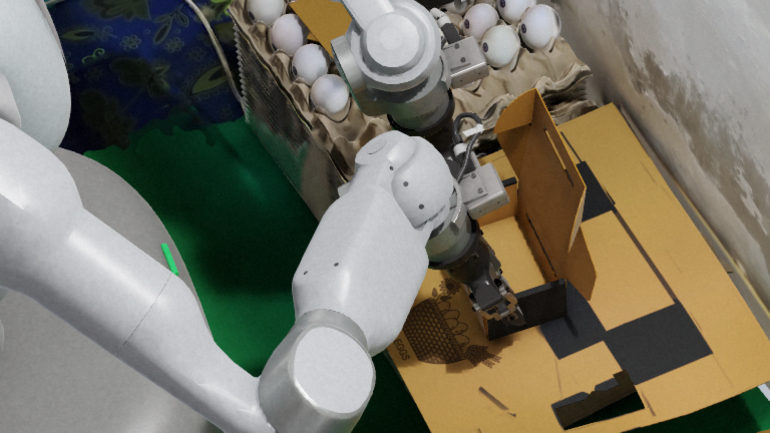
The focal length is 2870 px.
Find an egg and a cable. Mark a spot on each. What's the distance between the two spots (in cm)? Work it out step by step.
Egg: at (336, 89), depth ≈ 315.8 cm
Cable: at (212, 34), depth ≈ 351.0 cm
Gap in the image plane ≈ 17.9 cm
Depth gap = 351.0 - 315.8 = 35.2 cm
Straight-line distance = sqrt(gap in the image plane^2 + depth gap^2) = sqrt(17.9^2 + 35.2^2) = 39.5 cm
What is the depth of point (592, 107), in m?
3.236
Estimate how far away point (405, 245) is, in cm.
266.4
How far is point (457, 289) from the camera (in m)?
3.072
